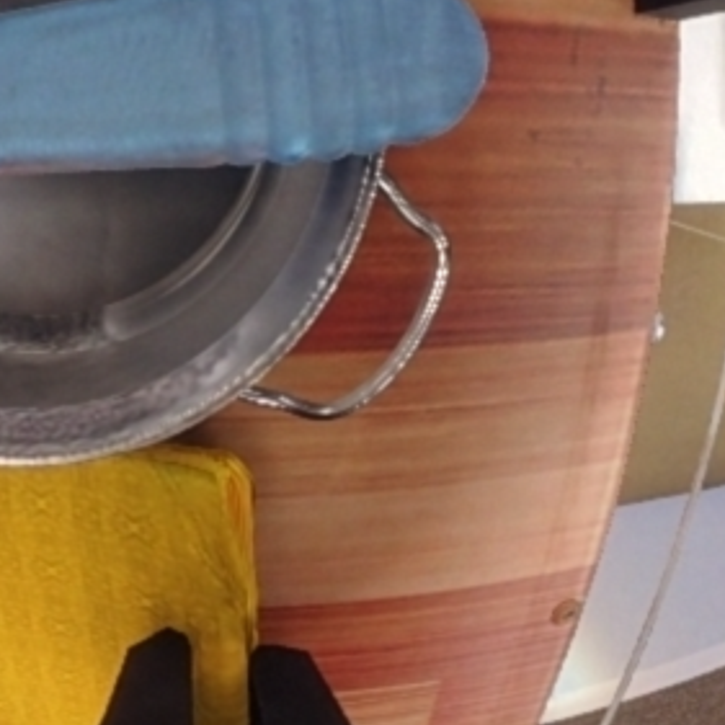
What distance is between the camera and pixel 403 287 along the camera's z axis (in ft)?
0.425

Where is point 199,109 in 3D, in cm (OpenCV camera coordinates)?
(-1.7, -2.7, 7.3)

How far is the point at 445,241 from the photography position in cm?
9.7

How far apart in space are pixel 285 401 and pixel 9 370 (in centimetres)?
4.4

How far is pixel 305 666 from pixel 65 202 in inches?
3.57

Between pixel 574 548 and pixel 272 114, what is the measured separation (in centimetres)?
13.1

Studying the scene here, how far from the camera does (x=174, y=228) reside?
0.372 feet

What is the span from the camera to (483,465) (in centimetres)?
14.9

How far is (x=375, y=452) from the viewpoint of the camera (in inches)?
5.55

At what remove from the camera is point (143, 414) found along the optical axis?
0.095 meters

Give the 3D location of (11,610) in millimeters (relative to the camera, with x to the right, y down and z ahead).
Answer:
(-66, 53, 129)

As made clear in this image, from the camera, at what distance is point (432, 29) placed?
0.071 m

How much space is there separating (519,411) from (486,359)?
15mm

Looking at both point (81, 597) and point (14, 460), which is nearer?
point (14, 460)

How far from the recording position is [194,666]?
12.3 cm

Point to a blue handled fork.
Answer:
(264,96)

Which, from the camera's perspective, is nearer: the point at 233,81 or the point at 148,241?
the point at 233,81
